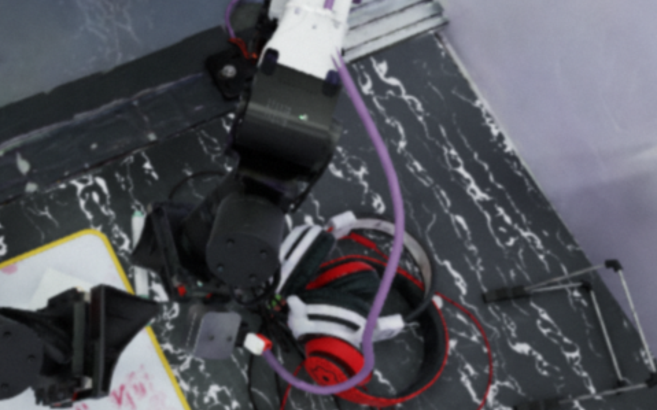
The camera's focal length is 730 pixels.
1. What distance is the point at (106, 117) from the camera at?
[1] 1942 mm [2] 944 mm
[2]
2. Compute the norm of the vector from the point at (482, 195) to the point at (558, 228).
[1] 44 mm [2] 74 mm [3] 125 mm
[3]
3. For this image, determine the depth of the point at (482, 195).
[1] 2138 mm [2] 1069 mm
[2]
